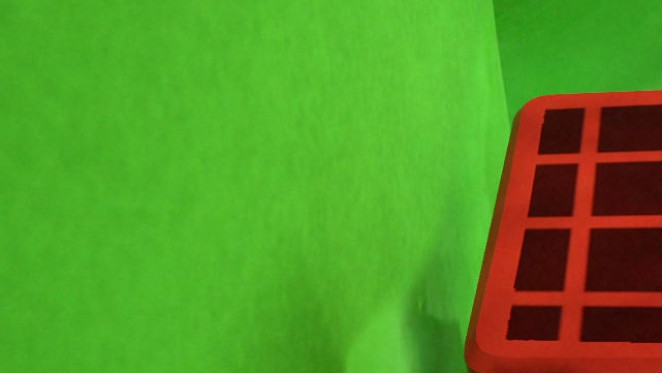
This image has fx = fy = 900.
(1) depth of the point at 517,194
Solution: 65.2 centimetres
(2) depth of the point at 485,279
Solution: 59.2 centimetres
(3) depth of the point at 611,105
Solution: 71.2 centimetres
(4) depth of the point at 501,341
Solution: 54.2 centimetres
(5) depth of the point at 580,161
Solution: 66.4 centimetres
